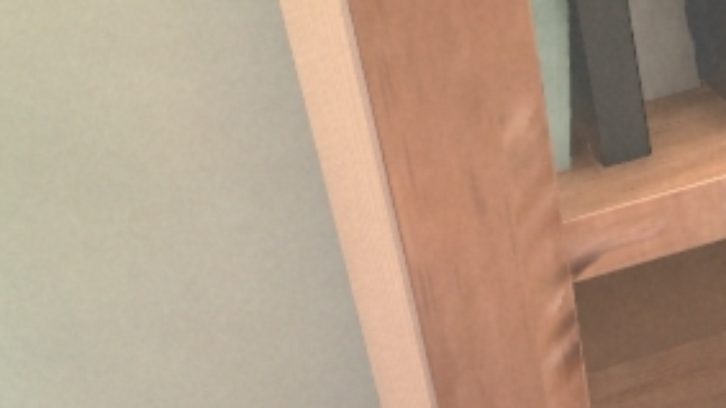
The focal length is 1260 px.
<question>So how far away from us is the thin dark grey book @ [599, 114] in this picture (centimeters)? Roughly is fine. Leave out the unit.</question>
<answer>38</answer>
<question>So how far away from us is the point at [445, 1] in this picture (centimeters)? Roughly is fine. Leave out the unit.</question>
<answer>26</answer>
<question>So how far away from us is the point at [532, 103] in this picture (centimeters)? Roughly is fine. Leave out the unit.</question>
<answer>27</answer>
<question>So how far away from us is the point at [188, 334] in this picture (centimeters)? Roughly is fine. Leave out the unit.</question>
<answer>79</answer>
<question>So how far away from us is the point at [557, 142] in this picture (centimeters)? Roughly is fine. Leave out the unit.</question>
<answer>38</answer>
